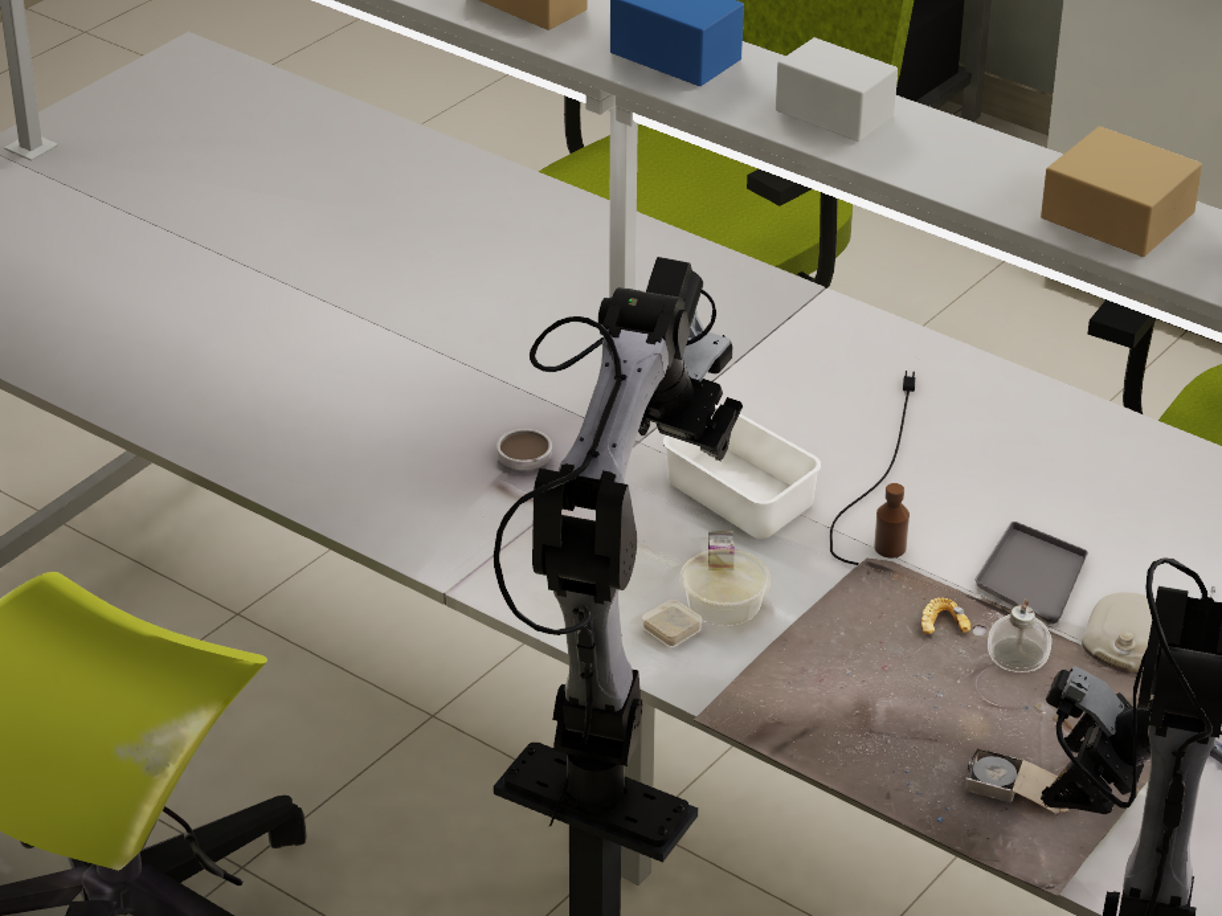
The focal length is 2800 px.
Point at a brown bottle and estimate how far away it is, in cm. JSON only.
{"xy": [886, 523], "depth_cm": 336.8}
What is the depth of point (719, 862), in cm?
405.6
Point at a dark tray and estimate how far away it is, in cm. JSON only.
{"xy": [1051, 576], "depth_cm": 337.0}
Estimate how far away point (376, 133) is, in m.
4.193
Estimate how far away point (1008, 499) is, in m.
3.498
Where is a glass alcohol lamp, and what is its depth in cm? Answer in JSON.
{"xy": [1029, 646], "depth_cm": 321.1}
